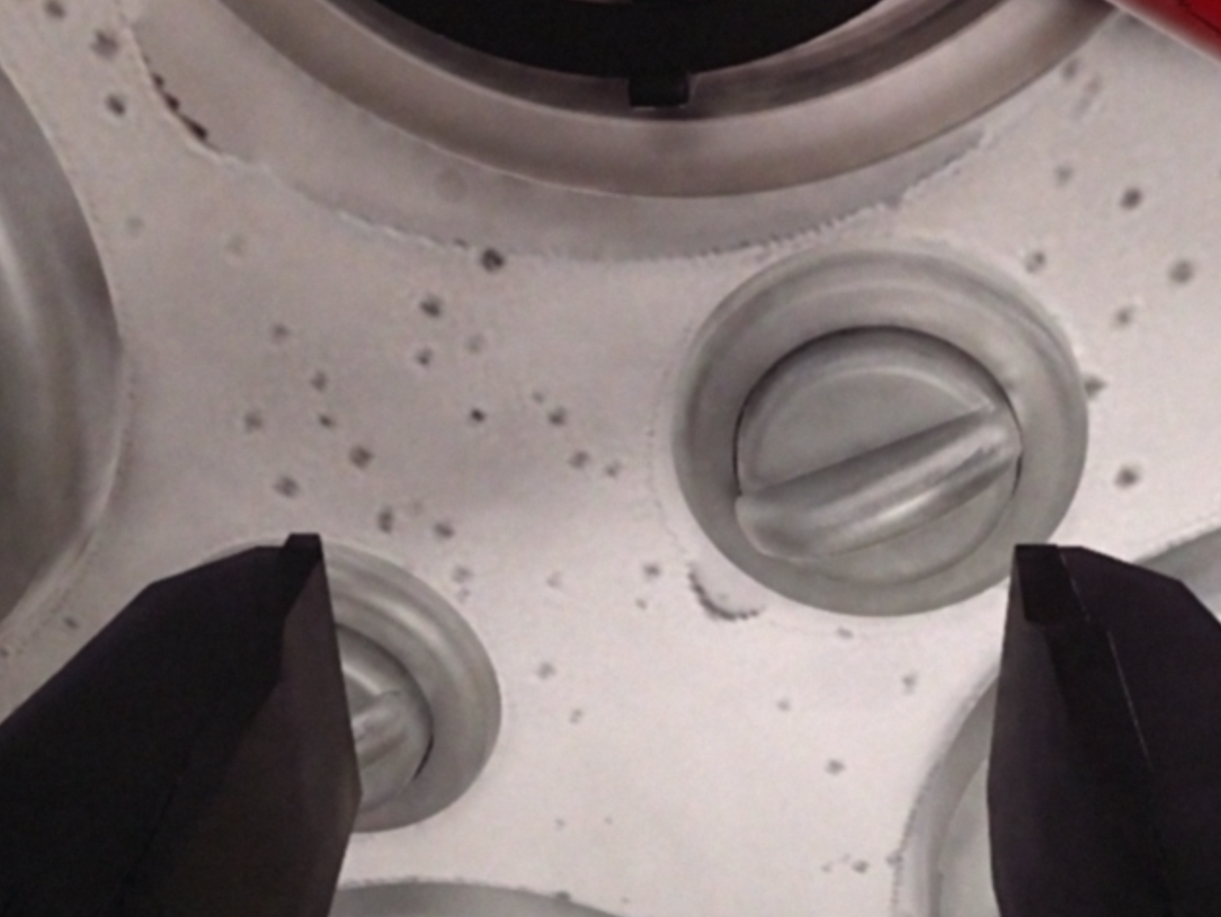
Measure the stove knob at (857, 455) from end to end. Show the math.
Physical span ≈ 3.4 cm
Opposite edges: (737, 452), (1015, 461)
Span in the image = sqrt((1015 - 737)^2 + (461 - 452)^2) = 278 px
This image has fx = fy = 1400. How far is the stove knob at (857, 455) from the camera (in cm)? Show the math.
Depth = focal length * physical span / span in the image = 1400 * 3.4 / 278 = 17.1 cm
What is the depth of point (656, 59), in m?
0.15
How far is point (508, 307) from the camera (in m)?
0.18
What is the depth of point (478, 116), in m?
0.16
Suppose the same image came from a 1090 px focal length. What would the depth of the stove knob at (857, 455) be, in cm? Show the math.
Depth = focal length * physical span / span in the image = 1090 * 3.4 / 278 = 13.3 cm
